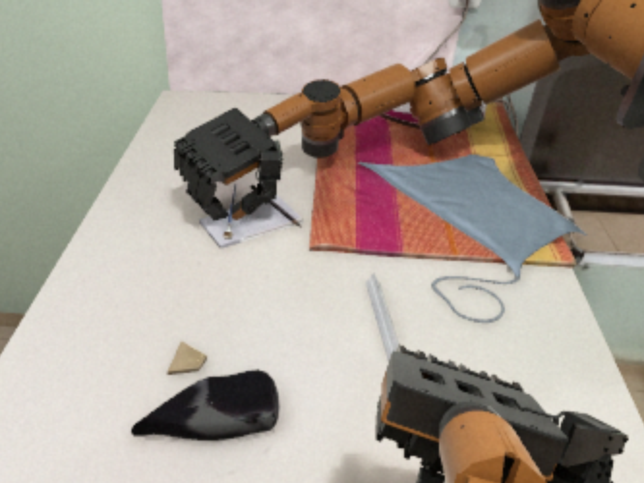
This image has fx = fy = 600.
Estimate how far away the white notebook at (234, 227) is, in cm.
118.4
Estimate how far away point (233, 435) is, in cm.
76.8
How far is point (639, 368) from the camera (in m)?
2.09
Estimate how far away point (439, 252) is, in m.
1.06
